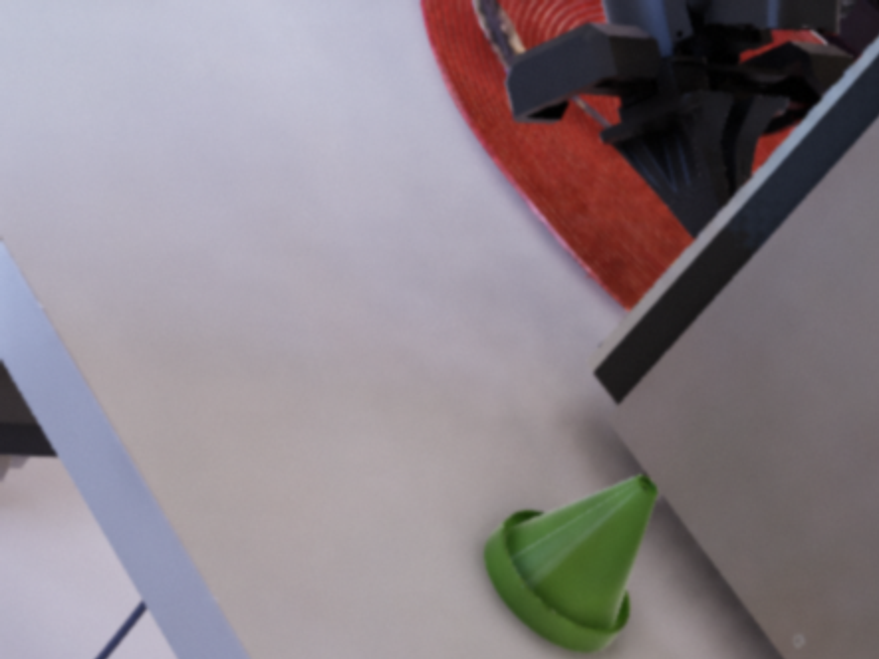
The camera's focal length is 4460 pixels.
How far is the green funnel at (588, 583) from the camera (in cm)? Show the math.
True size ≈ 6.1 cm
Endpoints: (564, 506), (607, 645)
Apparent size = √((607 − 564)² + (645 − 506)²) = 145 px
Depth = focal length × true size / apparent size = 4460 × 6.1 / 145 = 187.6 cm
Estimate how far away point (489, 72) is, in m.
2.136
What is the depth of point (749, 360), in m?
1.903
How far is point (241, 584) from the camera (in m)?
1.737
